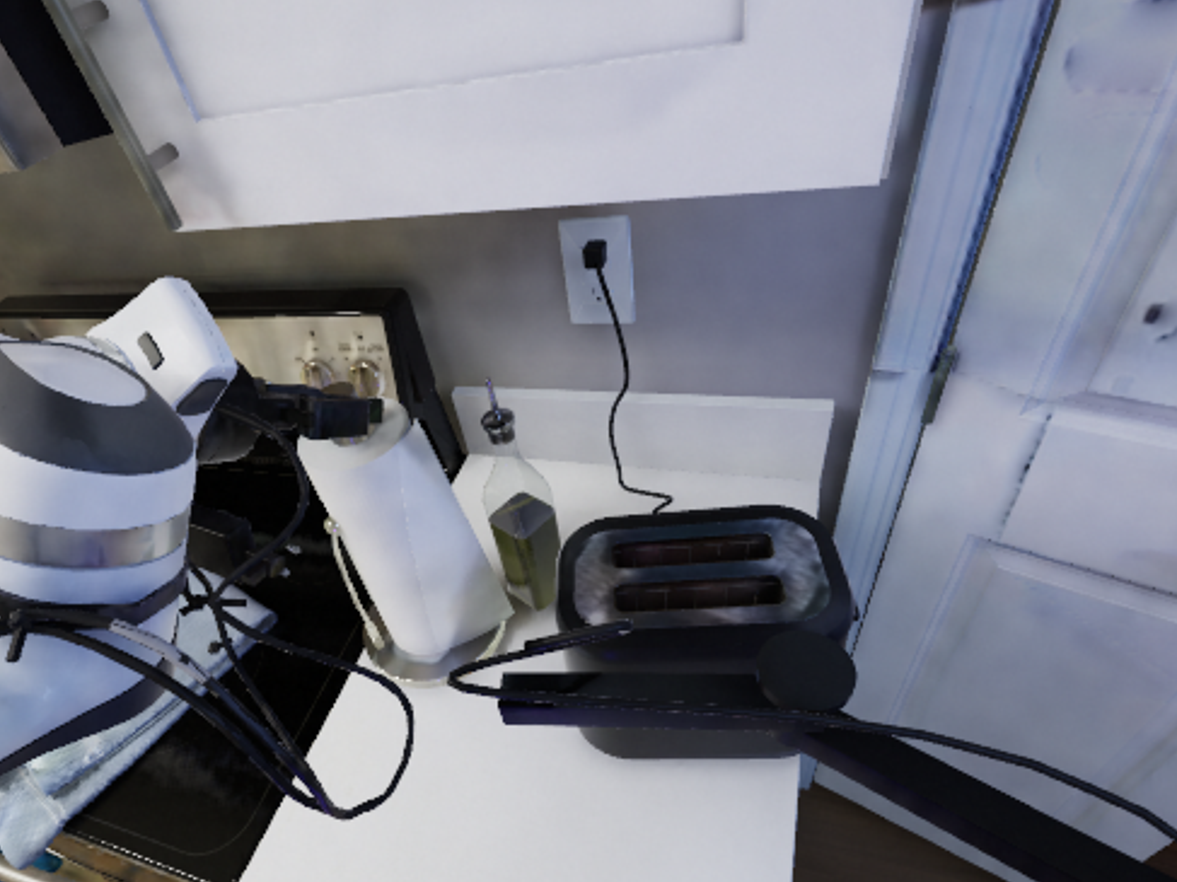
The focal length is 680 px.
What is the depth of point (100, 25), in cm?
40.3
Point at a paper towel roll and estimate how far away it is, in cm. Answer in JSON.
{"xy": [387, 653], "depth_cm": 78.5}
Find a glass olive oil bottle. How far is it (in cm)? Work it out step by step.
Pixel: (520, 527)
Endpoints: (493, 533), (555, 518)
Apparent span = √((555 - 493)² + (533 - 518)²) = 64 px
Physical span ≈ 6.9 cm
Distance = focal length · physical span / apparent span = 680 · 6.9 / 64 = 73.3 cm
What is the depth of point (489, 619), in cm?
76.6
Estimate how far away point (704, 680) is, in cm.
33.7
